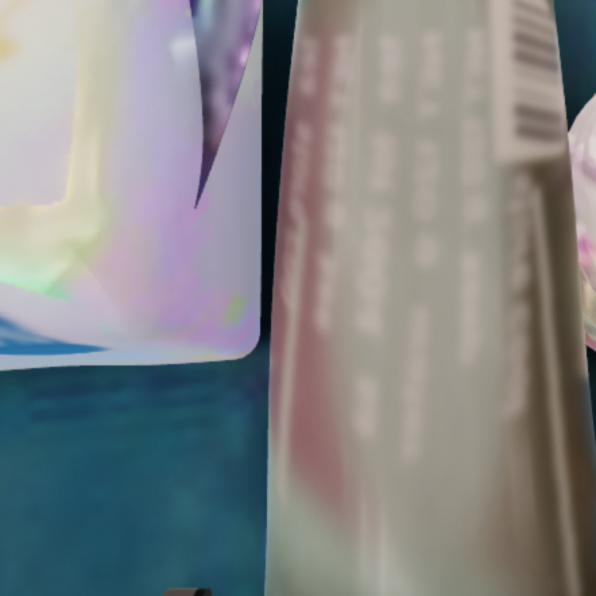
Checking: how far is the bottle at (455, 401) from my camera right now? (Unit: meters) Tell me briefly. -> The bottle at (455, 401) sits 0.082 m from the camera.
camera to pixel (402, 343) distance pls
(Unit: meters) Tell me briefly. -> The camera depth at pixel (402, 343) is 0.084 m.
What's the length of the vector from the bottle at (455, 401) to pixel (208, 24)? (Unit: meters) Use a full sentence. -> distance from the bottle at (455, 401) to pixel (208, 24) is roughly 0.073 m
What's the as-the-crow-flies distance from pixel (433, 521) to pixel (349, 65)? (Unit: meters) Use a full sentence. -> The vector from pixel (433, 521) to pixel (349, 65) has a length of 0.075 m.
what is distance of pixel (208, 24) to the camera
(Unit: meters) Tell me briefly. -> The z-distance from the camera to pixel (208, 24) is 0.089 m.
